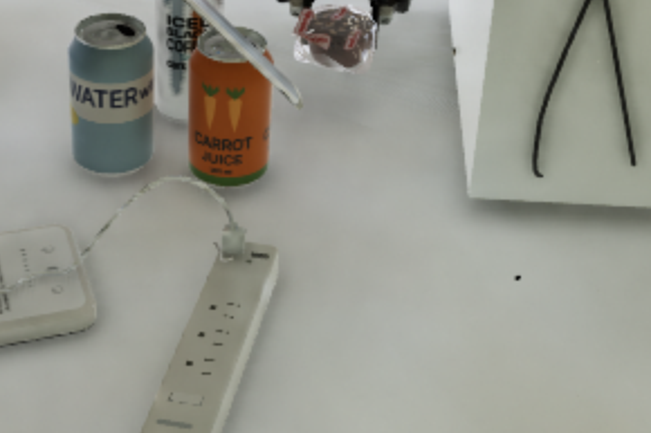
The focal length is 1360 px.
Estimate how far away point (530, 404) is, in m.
0.917
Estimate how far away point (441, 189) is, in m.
1.127
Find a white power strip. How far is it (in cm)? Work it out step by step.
Location: (232, 308)
Edge pixels: (179, 342), (244, 368)
Span in pixels = sqrt((244 - 179)^2 + (368 - 342)^2) = 70 px
Real span: about 4.7 cm
Distance = focal length * real span / span in pixels = 1360 * 4.7 / 70 = 91.3 cm
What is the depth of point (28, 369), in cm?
89.8
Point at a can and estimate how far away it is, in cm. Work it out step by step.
Location: (106, 117)
Edge pixels: (111, 14), (111, 176)
Span in pixels = 176 - 14 = 162 px
Real span: about 13.0 cm
Distance = focal length * real span / span in pixels = 1360 * 13.0 / 162 = 109.1 cm
